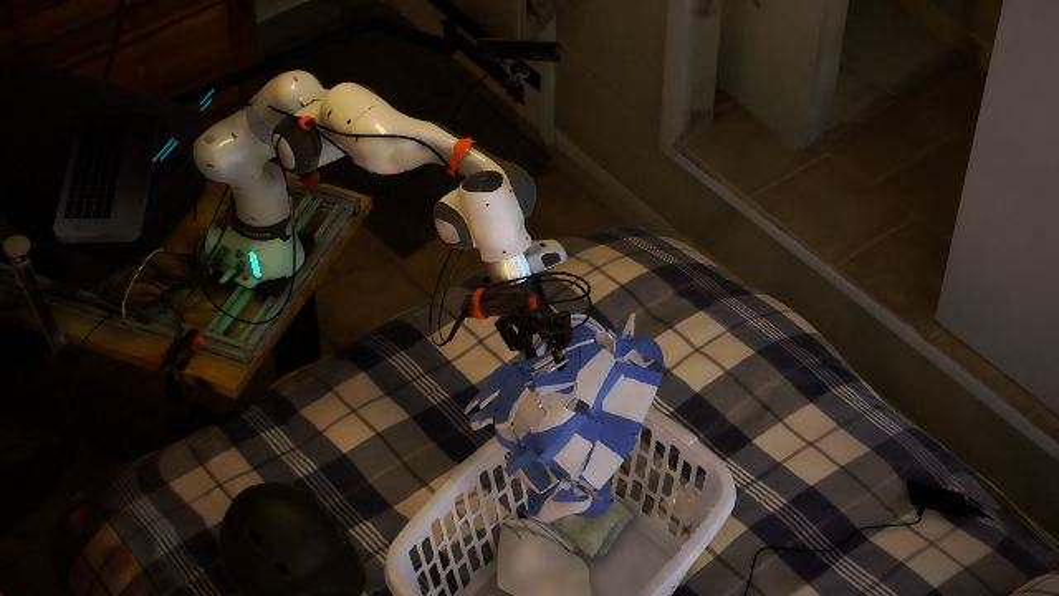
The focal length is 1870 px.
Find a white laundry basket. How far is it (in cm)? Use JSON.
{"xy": [652, 555], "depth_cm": 350.5}
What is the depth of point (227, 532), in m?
3.389
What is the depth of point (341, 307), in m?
4.853
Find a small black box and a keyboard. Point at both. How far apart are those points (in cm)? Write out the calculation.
Small black box: at (925, 497), depth ~ 354.5 cm
Keyboard: at (93, 171), depth ~ 380.3 cm
Gap in the image plane ~ 175.9 cm
Depth gap = 380.3 - 354.5 = 25.8 cm
Total distance = sqrt(gap in the image plane**2 + depth gap**2) = sqrt(175.9**2 + 25.8**2) = 177.8 cm
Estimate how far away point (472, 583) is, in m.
3.449
